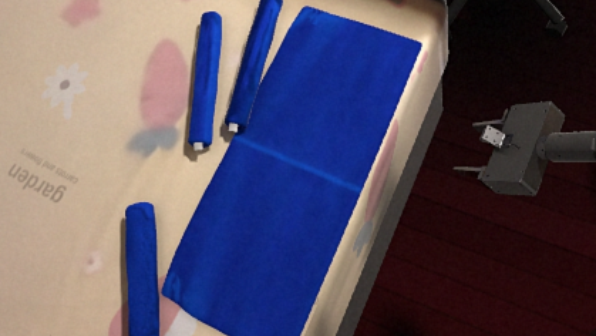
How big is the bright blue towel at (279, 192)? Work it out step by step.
Real size ≈ 69.0 cm
Opposite edges: (221, 331), (353, 20)
Apparent size = √((353 - 221)² + (331 - 20)²) = 338 px
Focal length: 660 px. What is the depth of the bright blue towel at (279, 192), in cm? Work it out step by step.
Distance from the camera = focal length × real size / apparent size = 660 × 69.0 / 338 = 134.7 cm
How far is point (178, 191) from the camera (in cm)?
135.4
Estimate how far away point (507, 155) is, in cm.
111.0
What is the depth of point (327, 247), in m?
1.236
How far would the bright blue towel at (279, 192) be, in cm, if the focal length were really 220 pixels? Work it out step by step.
Distance from the camera = focal length × real size / apparent size = 220 × 69.0 / 338 = 44.9 cm
